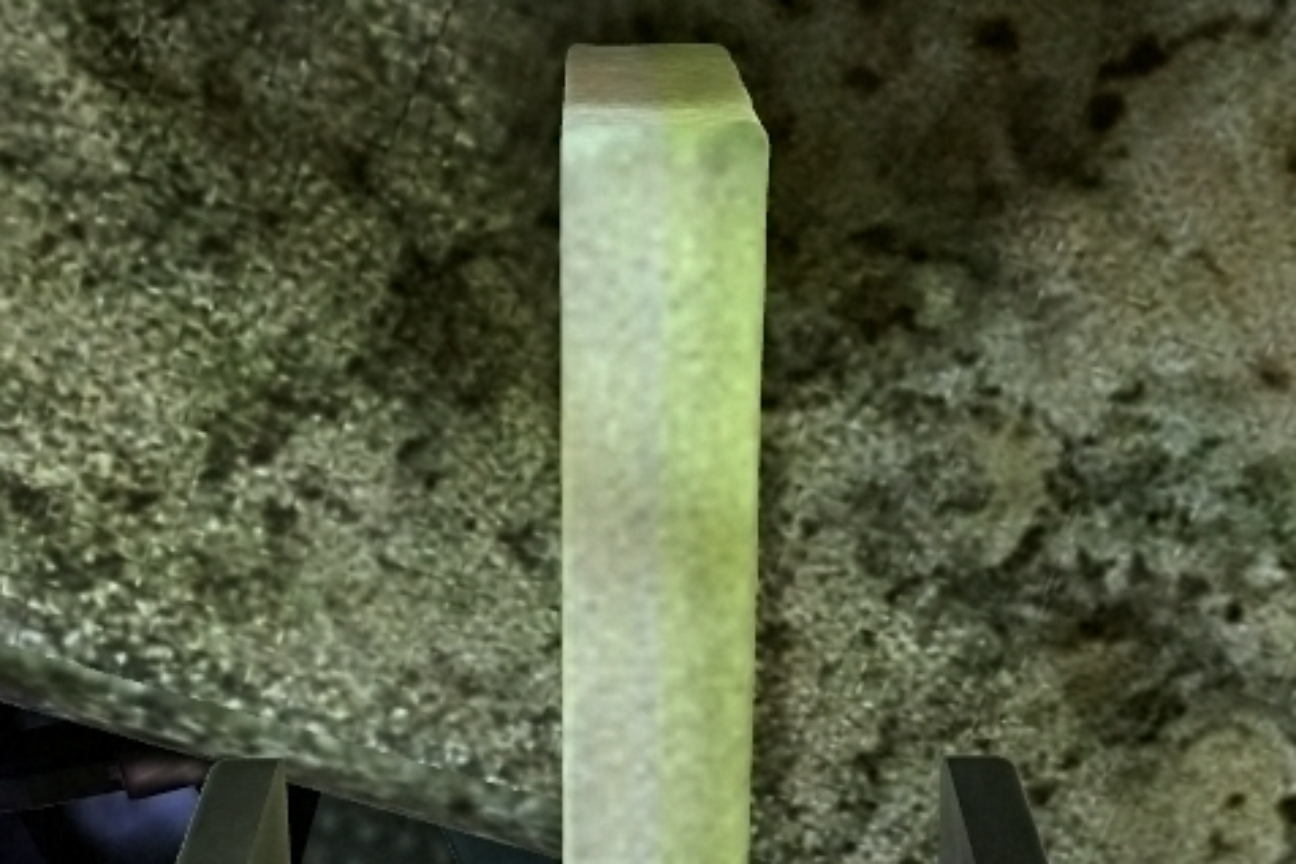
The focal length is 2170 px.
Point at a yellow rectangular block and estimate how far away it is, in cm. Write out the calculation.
Pixel: (634, 338)
Edges: (563, 558), (758, 558)
Apparent size = 758 - 563 = 195 px
Actual size ≈ 2.1 cm
Depth = focal length * actual size / apparent size = 2170 * 2.1 / 195 = 23.4 cm
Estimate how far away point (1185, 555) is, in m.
0.312
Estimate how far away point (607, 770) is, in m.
0.247
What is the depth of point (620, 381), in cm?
23.1
